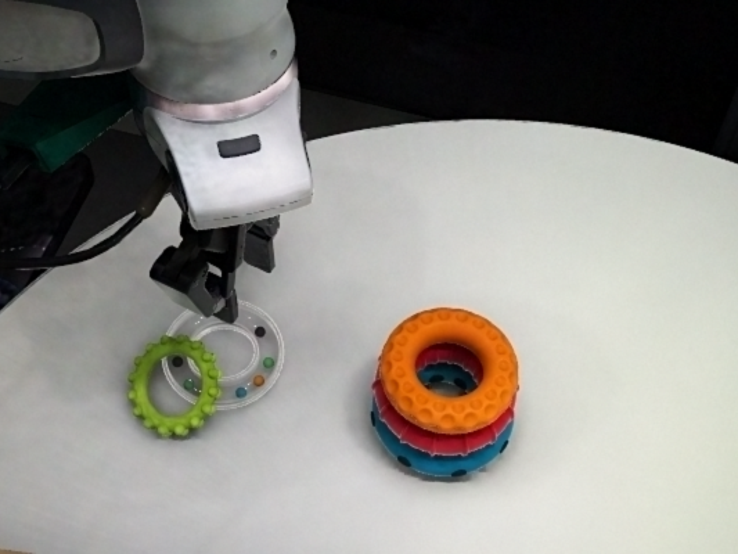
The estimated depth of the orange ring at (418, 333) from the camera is 0.773 metres.
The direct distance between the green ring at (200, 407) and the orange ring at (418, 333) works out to 0.153 metres.
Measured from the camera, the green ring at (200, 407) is 0.795 metres away.
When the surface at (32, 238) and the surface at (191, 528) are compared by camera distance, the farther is the surface at (32, 238).
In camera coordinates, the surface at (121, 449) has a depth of 0.804 metres.
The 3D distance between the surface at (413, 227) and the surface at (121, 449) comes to 0.274 metres.
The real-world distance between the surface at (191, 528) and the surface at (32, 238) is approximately 0.358 metres.
